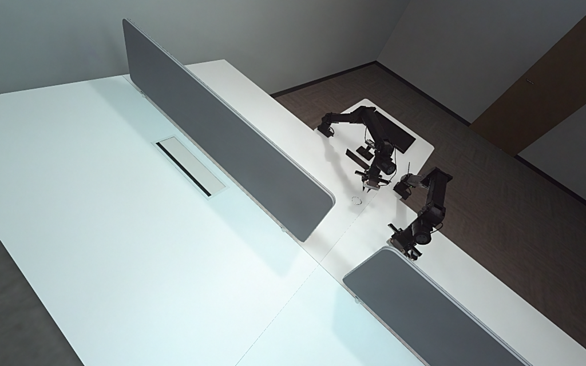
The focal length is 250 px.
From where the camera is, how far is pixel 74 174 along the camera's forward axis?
3.060 feet

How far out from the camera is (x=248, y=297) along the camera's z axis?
86.5 centimetres

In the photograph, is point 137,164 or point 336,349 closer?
point 336,349

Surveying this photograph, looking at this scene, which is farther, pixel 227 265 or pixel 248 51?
pixel 248 51

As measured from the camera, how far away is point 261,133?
2.955 feet

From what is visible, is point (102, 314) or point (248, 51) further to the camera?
point (248, 51)

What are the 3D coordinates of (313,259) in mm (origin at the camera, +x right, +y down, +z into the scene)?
(86, 315, 1039)

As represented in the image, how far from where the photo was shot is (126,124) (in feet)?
3.795

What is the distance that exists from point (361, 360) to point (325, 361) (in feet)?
0.440

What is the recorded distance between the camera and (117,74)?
1.558m

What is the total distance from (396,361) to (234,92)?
1.572m

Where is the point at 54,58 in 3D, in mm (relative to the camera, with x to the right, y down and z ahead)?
(-1200, -627, 1277)

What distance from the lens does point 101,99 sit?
47.38 inches

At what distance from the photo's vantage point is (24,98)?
1.067 meters

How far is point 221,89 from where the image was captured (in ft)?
5.168

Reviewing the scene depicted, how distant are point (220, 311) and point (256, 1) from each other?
7.100ft

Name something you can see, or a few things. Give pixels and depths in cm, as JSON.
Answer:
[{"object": "cable hatch lid", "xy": [171, 146], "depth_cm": 116.8}]

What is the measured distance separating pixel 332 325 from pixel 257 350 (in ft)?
0.901
